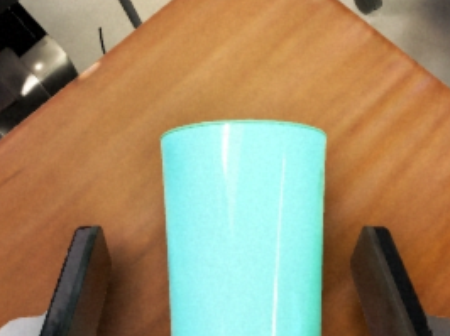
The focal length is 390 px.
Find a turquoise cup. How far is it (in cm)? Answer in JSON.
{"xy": [256, 265], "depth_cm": 8.8}
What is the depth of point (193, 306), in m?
0.092
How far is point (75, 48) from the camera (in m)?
1.018
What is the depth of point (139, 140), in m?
0.143
